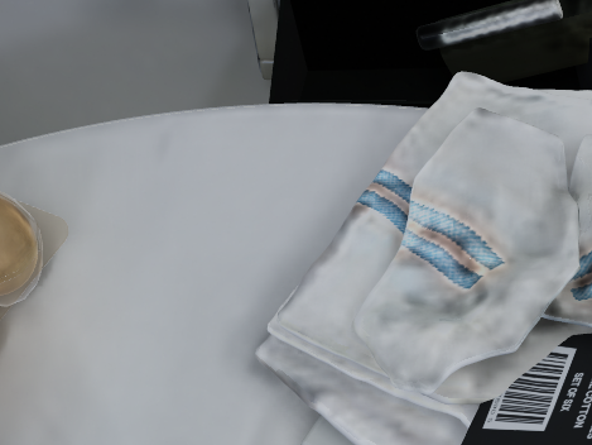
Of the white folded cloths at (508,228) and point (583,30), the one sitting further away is point (583,30).
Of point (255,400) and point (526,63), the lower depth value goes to point (255,400).
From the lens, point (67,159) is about 27.9 inches away.
